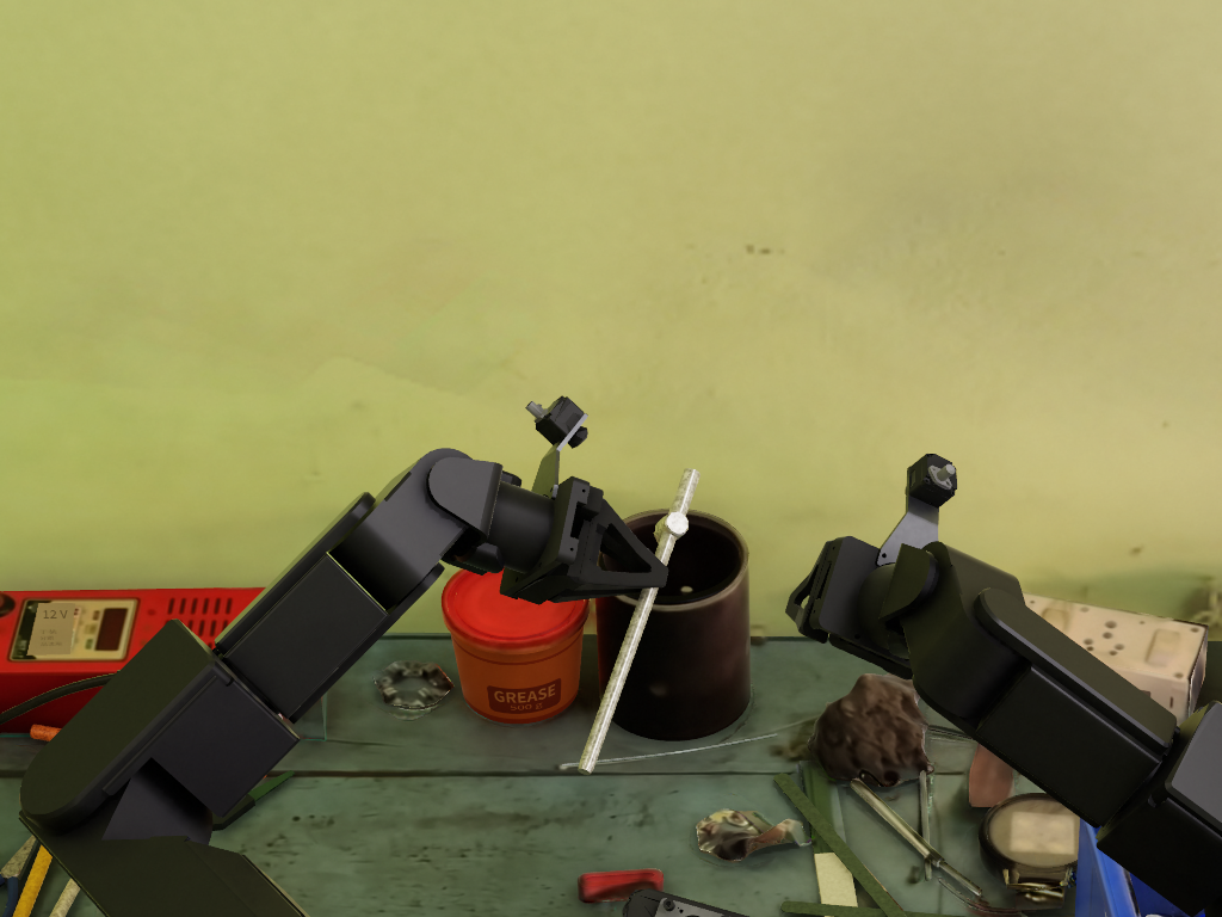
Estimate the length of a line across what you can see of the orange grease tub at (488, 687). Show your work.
Actual size: about 9.6 cm
Opposite edges: (460, 680), (579, 673)
Size in pixels = sqrt((579 - 460)^2 + (680 - 673)^2) = 119 px
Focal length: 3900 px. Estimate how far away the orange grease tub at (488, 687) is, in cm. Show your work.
Depth = focal length * actual size / size in pixels = 3900 * 9.6 / 119 = 314.6 cm
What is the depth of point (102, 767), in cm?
263.0
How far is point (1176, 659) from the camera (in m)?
3.083
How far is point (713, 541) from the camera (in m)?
3.116
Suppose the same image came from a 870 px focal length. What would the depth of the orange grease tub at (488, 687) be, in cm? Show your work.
Depth = focal length * actual size / size in pixels = 870 * 9.6 / 119 = 70.2 cm
